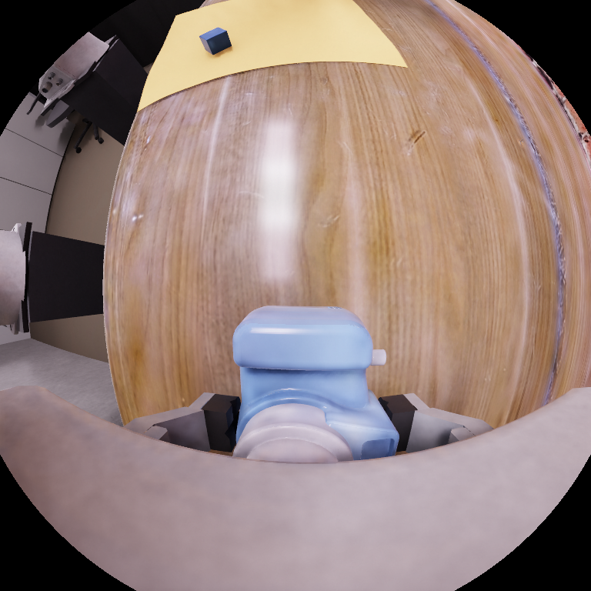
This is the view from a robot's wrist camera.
- The blue block seen at x=225, y=44 is how far from the camera? Use cm. Number only.
= 14.0
- I want to know how far pixel x=369, y=181 is from the camera. Use cm. Number only.
= 14.7
- Give the depth of pixel x=78, y=302 relative to the camera. Use cm. Number only.
= 28.8
- Is pixel x=161, y=374 less than 8 cm out from the lens?
= no
- the camera and pixel x=328, y=191 less than 6 cm apart?
= no
